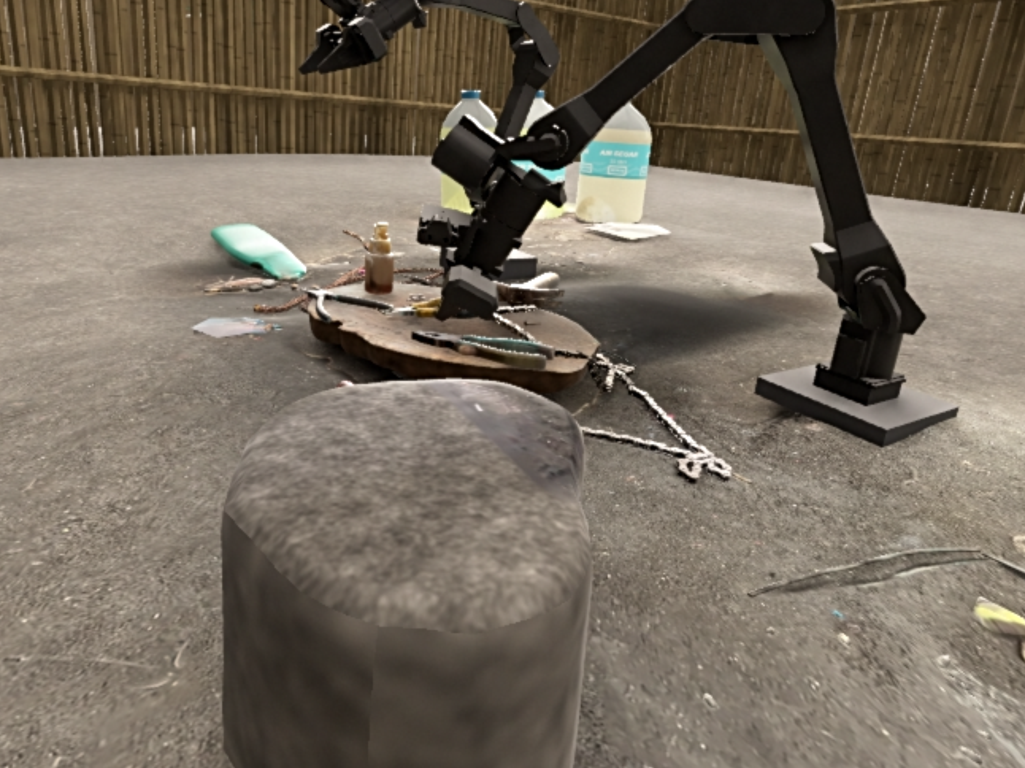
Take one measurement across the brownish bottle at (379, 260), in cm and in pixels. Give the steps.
Real size ≈ 9.5 cm
Edge pixels: (379, 226), (379, 295)
Apparent size = 295 − 226 = 69 px
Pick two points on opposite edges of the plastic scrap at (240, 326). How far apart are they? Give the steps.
Real size ≈ 11.2 cm
Edge pixels: (193, 329), (280, 325)
Apparent size = √((280 − 193)² + (329 − 325)²) = 87 px
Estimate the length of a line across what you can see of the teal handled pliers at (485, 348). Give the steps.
Real size ≈ 16.1 cm
Edge pixels: (411, 338), (552, 358)
Apparent size = √((552 − 411)² + (358 − 338)²) = 142 px
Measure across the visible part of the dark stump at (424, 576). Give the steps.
Real size ≈ 16.3 cm
Edge pixels: (222, 576), (593, 576)
Apparent size = 593 − 222 = 371 px
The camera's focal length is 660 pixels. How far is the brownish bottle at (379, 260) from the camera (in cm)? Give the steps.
Distance from the camera = focal length × real size / apparent size = 660 × 9.5 / 69 = 90.9 cm
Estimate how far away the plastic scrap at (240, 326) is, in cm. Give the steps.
Distance from the camera = focal length × real size / apparent size = 660 × 11.2 / 87 = 85.0 cm
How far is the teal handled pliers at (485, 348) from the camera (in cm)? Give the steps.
Distance from the camera = focal length × real size / apparent size = 660 × 16.1 / 142 = 74.8 cm
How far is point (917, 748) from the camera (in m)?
0.342
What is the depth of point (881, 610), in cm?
43.9
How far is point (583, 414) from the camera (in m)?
0.724
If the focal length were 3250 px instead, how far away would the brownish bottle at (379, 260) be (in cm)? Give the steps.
Distance from the camera = focal length × real size / apparent size = 3250 × 9.5 / 69 = 447.5 cm
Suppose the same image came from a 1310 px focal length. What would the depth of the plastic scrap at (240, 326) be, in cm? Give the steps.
Distance from the camera = focal length × real size / apparent size = 1310 × 11.2 / 87 = 168.6 cm
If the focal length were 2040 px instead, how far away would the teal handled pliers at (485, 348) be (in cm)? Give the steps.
Distance from the camera = focal length × real size / apparent size = 2040 × 16.1 / 142 = 231.3 cm
